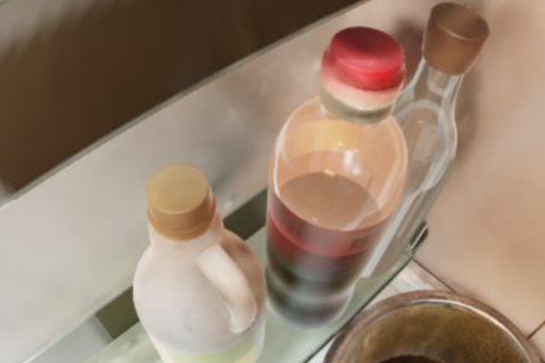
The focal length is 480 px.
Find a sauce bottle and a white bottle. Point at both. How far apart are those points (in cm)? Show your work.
Sauce bottle: at (327, 160), depth ≈ 21.3 cm
White bottle: at (182, 284), depth ≈ 23.8 cm
Offset in the image plane ≈ 9.3 cm
Depth offset = 23.8 - 21.3 = 2.5 cm
Straight-line distance = sqrt(offset in the image plane^2 + depth offset^2) = sqrt(9.3^2 + 2.5^2) = 9.6 cm
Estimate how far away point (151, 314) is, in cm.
25.9
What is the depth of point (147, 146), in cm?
27.5
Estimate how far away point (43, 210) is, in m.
0.244
